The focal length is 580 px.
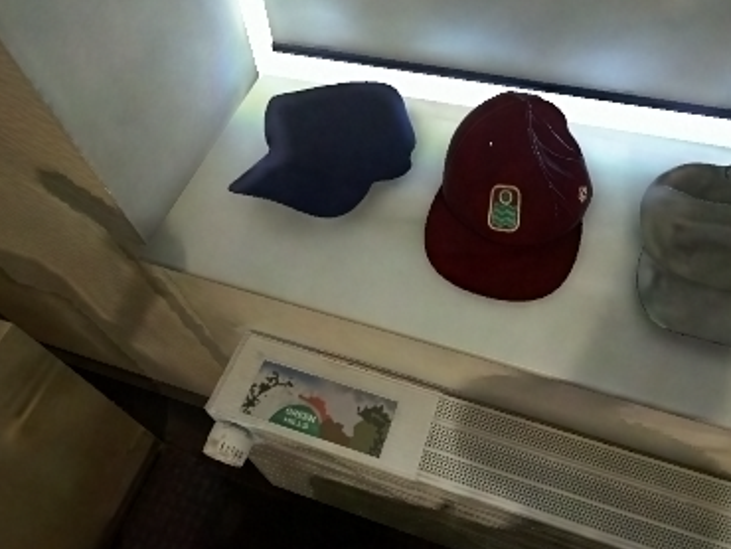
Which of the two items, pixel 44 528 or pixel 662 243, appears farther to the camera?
pixel 44 528

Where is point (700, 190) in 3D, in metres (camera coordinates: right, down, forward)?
(0.413, -0.103, 0.681)

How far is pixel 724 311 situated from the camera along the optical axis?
59.8 centimetres

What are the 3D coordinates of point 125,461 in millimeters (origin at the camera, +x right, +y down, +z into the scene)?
(-499, 389, 1287)

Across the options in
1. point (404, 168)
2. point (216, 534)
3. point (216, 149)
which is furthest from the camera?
point (216, 534)

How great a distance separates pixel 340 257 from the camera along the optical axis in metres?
0.711

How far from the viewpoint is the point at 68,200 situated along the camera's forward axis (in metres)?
0.714

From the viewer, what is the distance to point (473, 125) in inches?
26.20

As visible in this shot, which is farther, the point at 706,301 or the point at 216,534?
the point at 216,534

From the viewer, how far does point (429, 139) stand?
801 mm

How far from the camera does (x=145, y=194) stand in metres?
0.716

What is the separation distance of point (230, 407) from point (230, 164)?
1.075 feet

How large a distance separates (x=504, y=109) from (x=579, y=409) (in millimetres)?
376

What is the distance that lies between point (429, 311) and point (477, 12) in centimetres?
39.0

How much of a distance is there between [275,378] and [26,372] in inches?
16.57

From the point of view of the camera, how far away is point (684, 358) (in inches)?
23.83

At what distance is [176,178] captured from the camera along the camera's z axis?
767 mm
